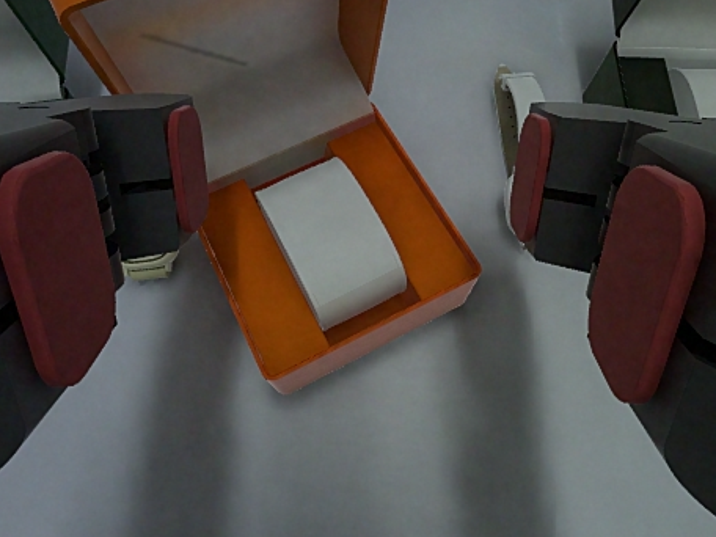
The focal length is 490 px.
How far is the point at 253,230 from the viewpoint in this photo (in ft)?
0.717

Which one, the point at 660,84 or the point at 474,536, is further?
the point at 660,84

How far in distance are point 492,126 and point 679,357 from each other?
0.238 metres

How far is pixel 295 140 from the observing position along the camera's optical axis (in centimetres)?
23.0

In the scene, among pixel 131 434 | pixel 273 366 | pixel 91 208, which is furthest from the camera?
pixel 131 434

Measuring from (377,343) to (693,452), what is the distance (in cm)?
16.1

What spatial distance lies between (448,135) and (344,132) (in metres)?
0.071

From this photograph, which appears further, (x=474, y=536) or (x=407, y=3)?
(x=407, y=3)

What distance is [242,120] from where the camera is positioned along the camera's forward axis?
0.743 feet

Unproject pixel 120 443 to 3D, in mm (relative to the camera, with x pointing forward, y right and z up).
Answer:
(216, -106, -78)

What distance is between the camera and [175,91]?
0.714 ft

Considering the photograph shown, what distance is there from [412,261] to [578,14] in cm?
21.9

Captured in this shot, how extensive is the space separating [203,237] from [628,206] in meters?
0.174

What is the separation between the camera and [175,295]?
24.3 cm

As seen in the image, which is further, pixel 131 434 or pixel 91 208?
pixel 131 434

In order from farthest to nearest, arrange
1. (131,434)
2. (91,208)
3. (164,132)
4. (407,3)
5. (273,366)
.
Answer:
(407,3) → (131,434) → (273,366) → (164,132) → (91,208)

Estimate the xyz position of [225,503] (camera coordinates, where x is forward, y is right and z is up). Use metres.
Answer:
(0.207, -0.057, -0.100)

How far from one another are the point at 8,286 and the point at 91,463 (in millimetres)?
185

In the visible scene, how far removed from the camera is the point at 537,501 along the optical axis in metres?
0.206

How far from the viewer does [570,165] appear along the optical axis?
122mm

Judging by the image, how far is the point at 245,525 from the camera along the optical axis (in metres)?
0.203

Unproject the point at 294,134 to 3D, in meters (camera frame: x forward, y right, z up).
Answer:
(0.229, -0.030, 0.062)

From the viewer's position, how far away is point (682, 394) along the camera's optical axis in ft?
0.205
